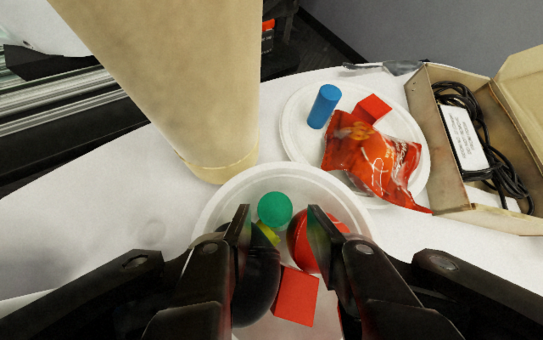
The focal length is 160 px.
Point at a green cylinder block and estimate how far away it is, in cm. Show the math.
Pixel: (274, 201)
Edge pixels: (258, 201), (291, 218)
Apparent size = sqrt((291 - 258)**2 + (218 - 201)**2) = 37 px
Real size ~ 3.0 cm
Depth = focal length * real size / apparent size = 160 * 3.0 / 37 = 13.0 cm
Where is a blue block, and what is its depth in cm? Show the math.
Pixel: (330, 91)
Edge pixels: (314, 102), (332, 111)
Apparent size = sqrt((332 - 314)**2 + (111 - 102)**2) = 20 px
Real size ~ 2.8 cm
Depth = focal length * real size / apparent size = 160 * 2.8 / 20 = 22.4 cm
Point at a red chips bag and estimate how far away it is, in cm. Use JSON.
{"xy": [347, 137], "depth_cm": 20.4}
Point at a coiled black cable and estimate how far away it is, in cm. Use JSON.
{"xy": [513, 189], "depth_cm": 19.4}
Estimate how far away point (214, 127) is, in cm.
10.6
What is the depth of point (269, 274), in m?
0.09
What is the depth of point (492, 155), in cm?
22.0
